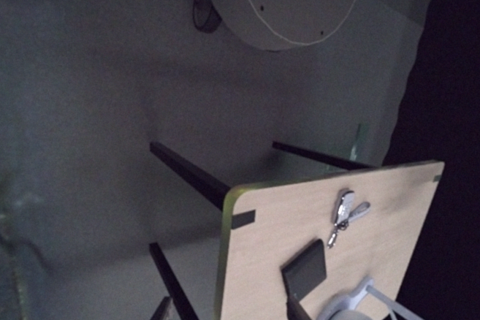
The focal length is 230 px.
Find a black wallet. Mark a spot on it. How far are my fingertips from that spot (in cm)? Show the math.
Where the fingertips would meet: pixel (229, 307), depth: about 17.4 cm
Black wallet: pixel (302, 274), depth: about 42.3 cm
Forward = object depth - fingertip depth = 42.3 - 17.4 = 24.9 cm
Right of the fingertips: about 14.1 cm
Down from the fingertips: about 9.0 cm
Total distance = sqrt(forward^2 + right^2 + down^2) = sqrt(24.9^2 + 14.1^2 + 9.0^2) = 30.0 cm
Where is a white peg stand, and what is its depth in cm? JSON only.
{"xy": [340, 304], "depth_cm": 56.5}
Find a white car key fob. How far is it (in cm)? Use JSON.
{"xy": [347, 200], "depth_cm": 43.8}
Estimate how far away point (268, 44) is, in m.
0.726
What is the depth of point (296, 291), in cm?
43.0
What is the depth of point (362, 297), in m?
0.632
